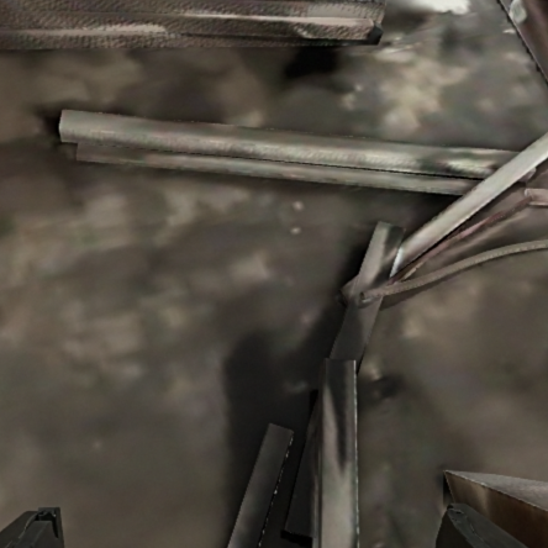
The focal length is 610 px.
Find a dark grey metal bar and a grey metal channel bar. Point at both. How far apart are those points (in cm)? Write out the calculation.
Dark grey metal bar: at (377, 272), depth: about 39.6 cm
Grey metal channel bar: at (300, 141), depth: about 42.6 cm
Difference across the image: about 10.3 cm
Depth difference = 42.6 - 39.6 = 3.0 cm
Distance = sqrt(difference across the image^2 + depth difference^2) = sqrt(10.3^2 + 3.0^2) = 10.7 cm
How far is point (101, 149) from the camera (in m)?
0.412
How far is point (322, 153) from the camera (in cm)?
42.6
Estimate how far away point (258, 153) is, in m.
0.426
